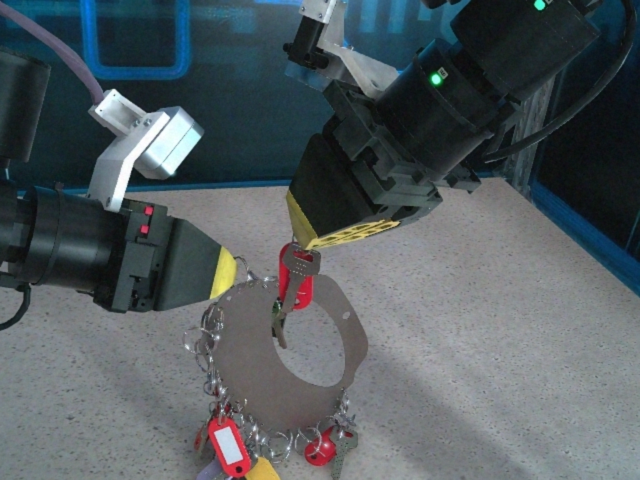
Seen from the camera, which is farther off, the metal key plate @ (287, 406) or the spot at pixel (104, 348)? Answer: spot at pixel (104, 348)
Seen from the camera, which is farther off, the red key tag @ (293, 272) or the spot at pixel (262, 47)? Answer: spot at pixel (262, 47)
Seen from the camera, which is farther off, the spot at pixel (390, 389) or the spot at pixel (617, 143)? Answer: spot at pixel (617, 143)
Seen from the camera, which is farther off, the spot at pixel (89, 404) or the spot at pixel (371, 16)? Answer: spot at pixel (371, 16)
